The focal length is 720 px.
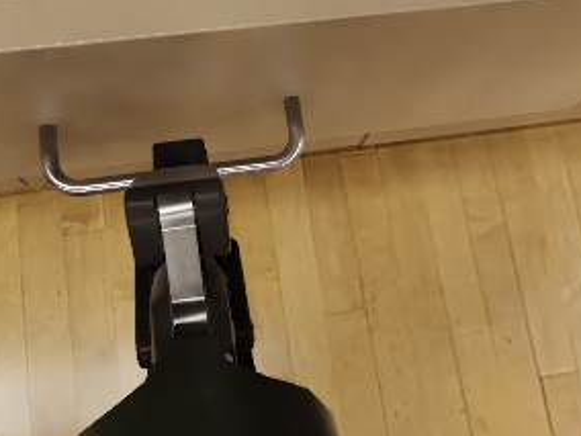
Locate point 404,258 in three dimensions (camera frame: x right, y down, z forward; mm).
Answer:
(167, 58, 1048)

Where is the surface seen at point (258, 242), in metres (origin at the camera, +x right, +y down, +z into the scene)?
(-0.044, 0.033, 1.036)

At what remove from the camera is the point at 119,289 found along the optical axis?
1010 mm

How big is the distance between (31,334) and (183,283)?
86.2 centimetres

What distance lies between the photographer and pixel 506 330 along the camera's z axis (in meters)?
1.043

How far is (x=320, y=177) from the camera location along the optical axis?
3.473 ft

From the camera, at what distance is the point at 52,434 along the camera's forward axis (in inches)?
38.35

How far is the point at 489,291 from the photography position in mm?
1051

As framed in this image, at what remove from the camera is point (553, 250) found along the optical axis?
3.505ft

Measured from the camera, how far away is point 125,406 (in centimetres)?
18.8

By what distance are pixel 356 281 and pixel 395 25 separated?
2.664ft

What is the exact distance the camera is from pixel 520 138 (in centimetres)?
109.4

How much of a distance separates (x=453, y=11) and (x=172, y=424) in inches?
6.22

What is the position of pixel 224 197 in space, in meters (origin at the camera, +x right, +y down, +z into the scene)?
(-0.018, -0.006, 0.199)

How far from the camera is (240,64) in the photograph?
258 millimetres
